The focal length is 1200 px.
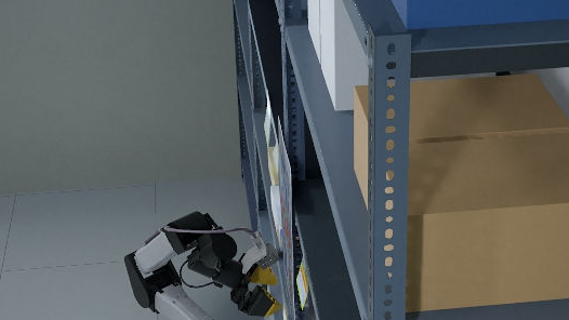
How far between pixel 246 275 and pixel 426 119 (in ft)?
2.882

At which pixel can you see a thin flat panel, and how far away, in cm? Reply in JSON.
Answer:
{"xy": [287, 231], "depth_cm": 268.3}

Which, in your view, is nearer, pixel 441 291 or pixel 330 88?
pixel 441 291

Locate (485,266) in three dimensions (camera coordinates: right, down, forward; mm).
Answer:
(251, 133, 1500)

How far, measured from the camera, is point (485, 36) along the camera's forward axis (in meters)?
1.318

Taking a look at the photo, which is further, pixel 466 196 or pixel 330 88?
pixel 330 88

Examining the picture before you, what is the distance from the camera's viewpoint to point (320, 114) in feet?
6.739

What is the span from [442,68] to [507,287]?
357mm

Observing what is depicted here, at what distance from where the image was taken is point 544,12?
1347 millimetres

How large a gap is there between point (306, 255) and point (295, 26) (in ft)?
1.517

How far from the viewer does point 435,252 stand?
1.483 meters

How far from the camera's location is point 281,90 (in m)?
3.068

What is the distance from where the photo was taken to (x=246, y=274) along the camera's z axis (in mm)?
2474

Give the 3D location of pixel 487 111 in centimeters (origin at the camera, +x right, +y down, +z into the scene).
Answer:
(28.9, -6.9, 170.7)

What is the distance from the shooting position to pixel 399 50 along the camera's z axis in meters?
1.281

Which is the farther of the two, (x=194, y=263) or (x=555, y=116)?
(x=194, y=263)

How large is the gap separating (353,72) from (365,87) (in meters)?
0.237

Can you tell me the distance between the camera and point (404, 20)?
4.428ft
